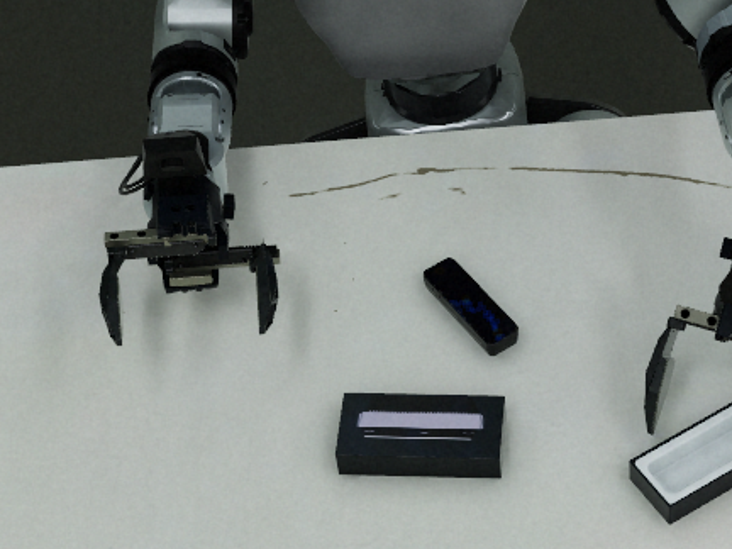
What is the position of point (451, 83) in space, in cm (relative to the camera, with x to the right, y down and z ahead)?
(7.0, -15.5, 181.1)

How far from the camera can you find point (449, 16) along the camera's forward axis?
1713 millimetres

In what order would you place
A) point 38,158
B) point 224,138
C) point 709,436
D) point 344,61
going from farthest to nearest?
point 38,158 > point 344,61 > point 224,138 > point 709,436

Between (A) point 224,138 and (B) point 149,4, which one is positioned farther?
(B) point 149,4

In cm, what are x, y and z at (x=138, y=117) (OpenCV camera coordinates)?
(-29.3, -20.2, 288.6)

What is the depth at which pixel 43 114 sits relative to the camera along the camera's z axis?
2.907 meters

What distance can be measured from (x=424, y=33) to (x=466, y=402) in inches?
13.68

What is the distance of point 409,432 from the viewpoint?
1.503 m

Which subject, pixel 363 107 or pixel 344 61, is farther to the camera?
pixel 363 107

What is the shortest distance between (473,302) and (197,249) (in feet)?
0.662

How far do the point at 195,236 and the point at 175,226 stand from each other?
17 mm

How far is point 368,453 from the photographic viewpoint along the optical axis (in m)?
1.496

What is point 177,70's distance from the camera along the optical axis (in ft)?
5.458

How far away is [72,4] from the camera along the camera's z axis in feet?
9.982

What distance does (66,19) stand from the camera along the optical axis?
9.918 ft

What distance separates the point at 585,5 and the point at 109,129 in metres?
0.645

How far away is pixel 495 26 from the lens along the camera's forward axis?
1.733 m

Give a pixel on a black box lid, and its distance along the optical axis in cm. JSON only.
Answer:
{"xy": [460, 429], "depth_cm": 150.1}
